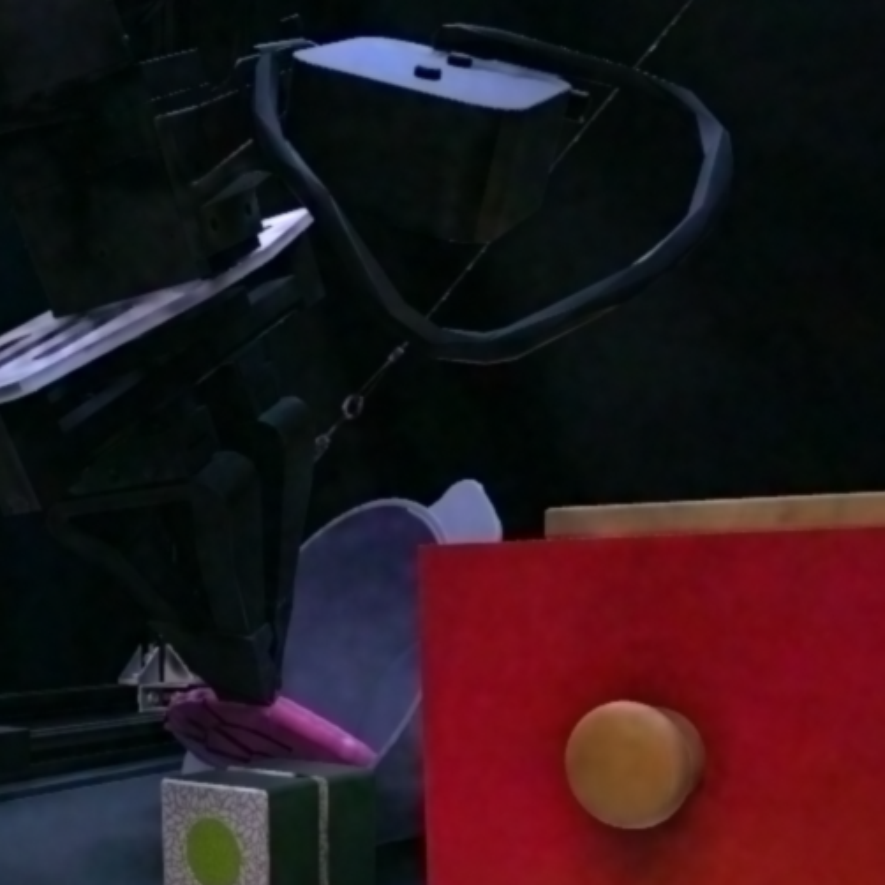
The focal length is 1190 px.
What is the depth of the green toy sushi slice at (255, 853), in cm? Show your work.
Real size: about 4.1 cm
Edge pixels: (164, 853), (319, 853)
Apparent size = 319 - 164 = 155 px
Depth = focal length * real size / apparent size = 1190 * 4.1 / 155 = 31.5 cm
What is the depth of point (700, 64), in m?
0.673
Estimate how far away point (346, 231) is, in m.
0.199
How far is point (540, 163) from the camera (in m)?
0.237
